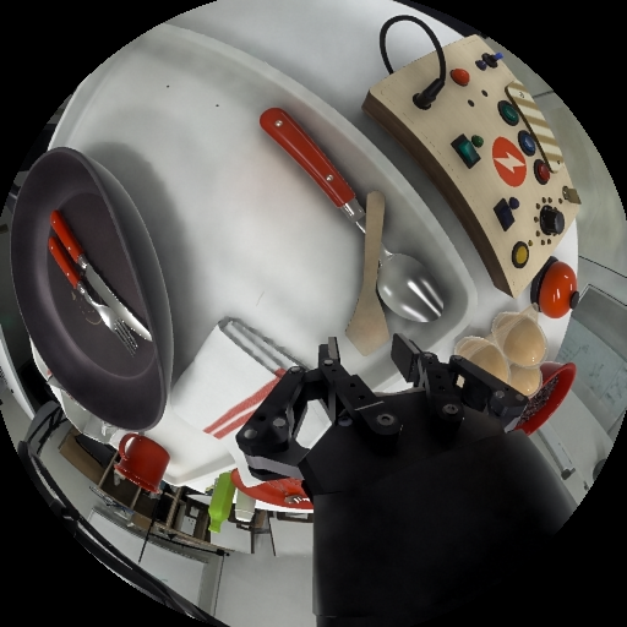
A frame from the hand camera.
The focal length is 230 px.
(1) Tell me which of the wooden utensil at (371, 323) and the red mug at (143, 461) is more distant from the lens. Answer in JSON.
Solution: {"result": "red mug"}
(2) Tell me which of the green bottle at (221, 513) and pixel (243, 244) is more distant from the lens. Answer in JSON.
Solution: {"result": "green bottle at (221, 513)"}
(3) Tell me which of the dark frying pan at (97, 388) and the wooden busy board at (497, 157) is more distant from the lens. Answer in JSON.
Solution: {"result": "dark frying pan"}
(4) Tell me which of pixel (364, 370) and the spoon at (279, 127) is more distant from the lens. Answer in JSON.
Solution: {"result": "pixel (364, 370)"}
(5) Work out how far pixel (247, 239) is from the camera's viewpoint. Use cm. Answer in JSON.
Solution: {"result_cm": 14.9}
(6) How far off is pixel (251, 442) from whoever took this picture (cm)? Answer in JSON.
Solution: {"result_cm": 6.9}
